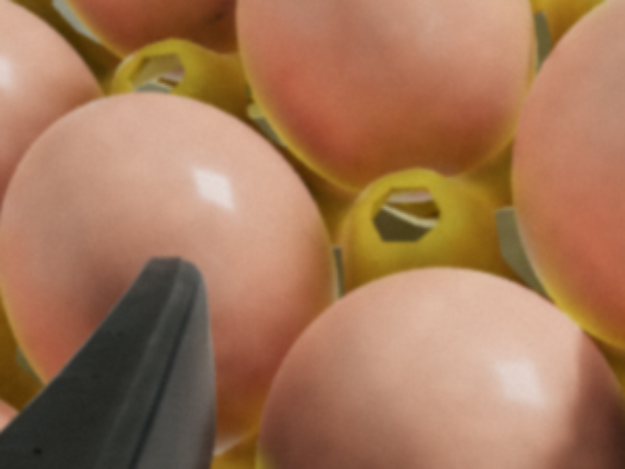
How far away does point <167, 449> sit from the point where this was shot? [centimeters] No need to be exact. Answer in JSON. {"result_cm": 11}
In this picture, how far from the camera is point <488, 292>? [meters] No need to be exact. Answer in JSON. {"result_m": 0.12}
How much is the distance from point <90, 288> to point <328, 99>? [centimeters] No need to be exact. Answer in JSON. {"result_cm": 4}
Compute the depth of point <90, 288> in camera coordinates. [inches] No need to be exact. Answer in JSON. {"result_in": 5}
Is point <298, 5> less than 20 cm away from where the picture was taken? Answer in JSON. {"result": true}
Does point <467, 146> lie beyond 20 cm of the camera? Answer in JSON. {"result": false}
